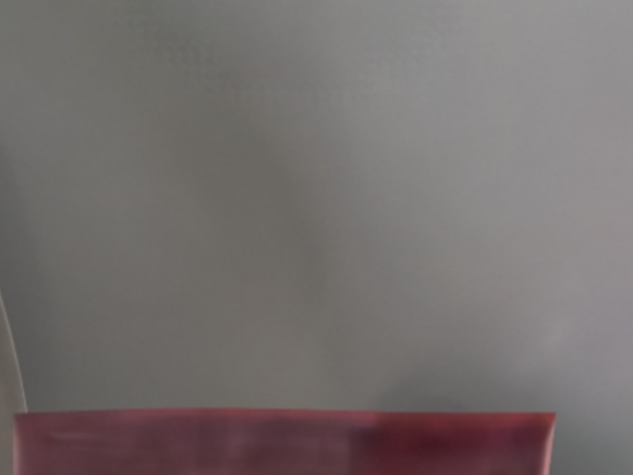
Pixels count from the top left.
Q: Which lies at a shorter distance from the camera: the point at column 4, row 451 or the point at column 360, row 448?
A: the point at column 360, row 448
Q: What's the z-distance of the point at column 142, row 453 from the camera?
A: 0.098 m
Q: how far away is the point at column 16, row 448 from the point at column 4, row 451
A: 0.116 m
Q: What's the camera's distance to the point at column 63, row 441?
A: 0.098 m
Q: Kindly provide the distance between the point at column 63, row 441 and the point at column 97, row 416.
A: 0.003 m
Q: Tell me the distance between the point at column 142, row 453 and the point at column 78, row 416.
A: 0.006 m
